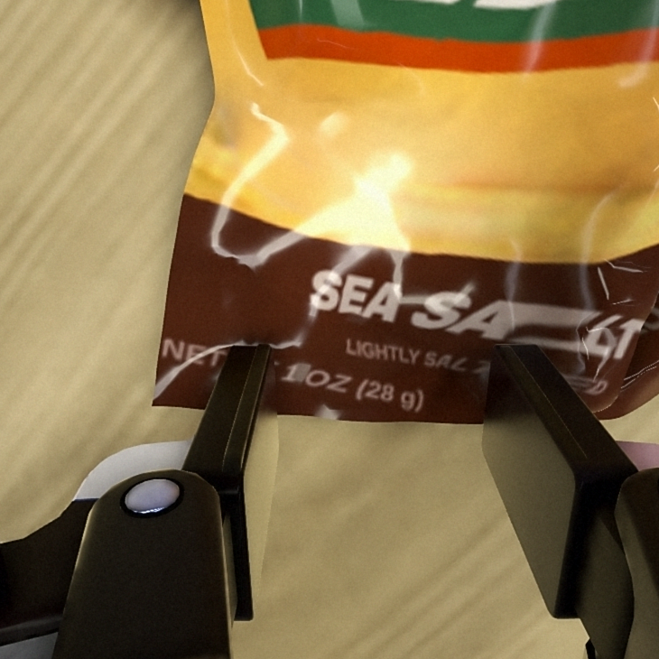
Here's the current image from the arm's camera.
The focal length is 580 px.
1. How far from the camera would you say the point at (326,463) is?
About 0.139 m
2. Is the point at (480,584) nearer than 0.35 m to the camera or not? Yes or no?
Yes
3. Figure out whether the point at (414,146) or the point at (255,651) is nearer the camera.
The point at (414,146)
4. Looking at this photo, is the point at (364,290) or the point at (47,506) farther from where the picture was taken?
The point at (47,506)
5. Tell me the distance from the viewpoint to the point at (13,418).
About 0.137 m
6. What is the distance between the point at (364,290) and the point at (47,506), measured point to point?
About 0.098 m
